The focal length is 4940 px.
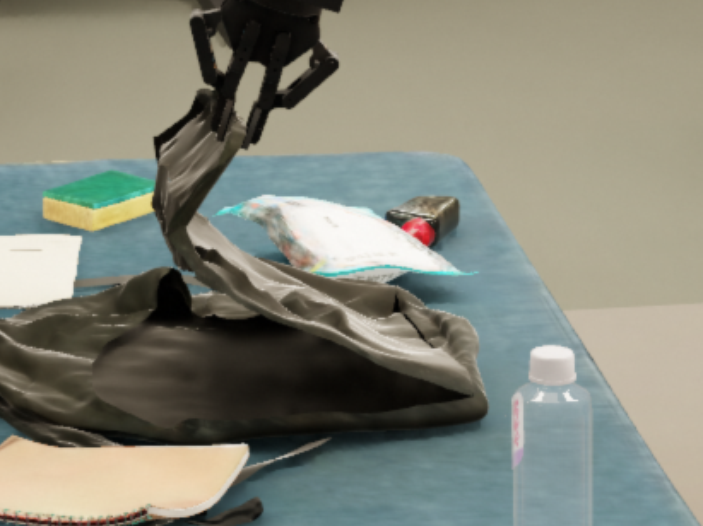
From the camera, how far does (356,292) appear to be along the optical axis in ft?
14.088

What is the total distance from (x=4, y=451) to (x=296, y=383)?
1.044ft

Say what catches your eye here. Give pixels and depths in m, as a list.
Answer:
- dark backpack (269, 371): 4.227 m
- dark bottle (447, 219): 4.597 m
- clear water bottle (539, 492): 3.729 m
- white paper booklet (12, 272): 4.480 m
- tan spiral notebook (135, 484): 3.918 m

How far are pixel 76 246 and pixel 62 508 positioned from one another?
71.2 centimetres

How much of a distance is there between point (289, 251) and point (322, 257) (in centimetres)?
4.3

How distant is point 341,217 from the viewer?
449.4cm

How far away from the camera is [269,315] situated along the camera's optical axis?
4.008m

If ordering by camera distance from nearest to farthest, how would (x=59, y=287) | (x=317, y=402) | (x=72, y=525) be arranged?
(x=72, y=525), (x=317, y=402), (x=59, y=287)

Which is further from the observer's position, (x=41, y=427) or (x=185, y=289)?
(x=185, y=289)

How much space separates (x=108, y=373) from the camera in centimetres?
421.9

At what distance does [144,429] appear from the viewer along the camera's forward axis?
403.5cm

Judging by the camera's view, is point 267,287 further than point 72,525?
Yes

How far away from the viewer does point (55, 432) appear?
13.288 ft

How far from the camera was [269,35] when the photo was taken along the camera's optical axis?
4.044 m

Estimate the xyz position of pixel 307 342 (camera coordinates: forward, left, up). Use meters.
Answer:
(4.308, 0.039, -0.069)

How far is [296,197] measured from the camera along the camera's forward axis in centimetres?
452.6

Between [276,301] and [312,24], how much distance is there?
22.9cm

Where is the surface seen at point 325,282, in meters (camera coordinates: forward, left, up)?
(4.295, 0.022, -0.017)
